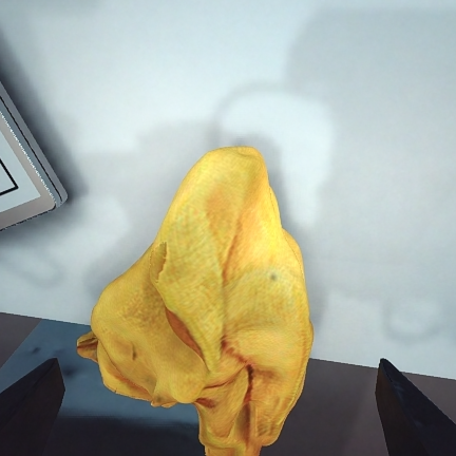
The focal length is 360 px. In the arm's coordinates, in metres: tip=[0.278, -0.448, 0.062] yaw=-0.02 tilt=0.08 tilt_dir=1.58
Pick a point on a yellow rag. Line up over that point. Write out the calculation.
Yellow rag: at (217, 259)
Going straight down, the gripper lands at: (228, 295)
Gap right in the image ≈ -0.004 m
Gap up in the image ≈ 0.016 m
Image right, in the arm's axes = (cos(yaw), sin(yaw)) = (cos(-0.02), sin(-0.02)) = (1.000, -0.020)
Image up, in the arm's axes = (-sin(yaw), cos(yaw)) = (0.020, 1.000)
Move = gap right × image right + gap up × image up = -0.004 × (1.000, -0.020) + 0.016 × (0.020, 1.000) = (-0.004, 0.016) m
Goal = tip + move = (0.278, -0.448) + (-0.004, 0.016) = (0.274, -0.432) m
Distance to move = √((-0.004)² + 0.016²) = 0.016 m
Lined up before moving (within 0.02 m)? 0.016 < 0.02, so yes
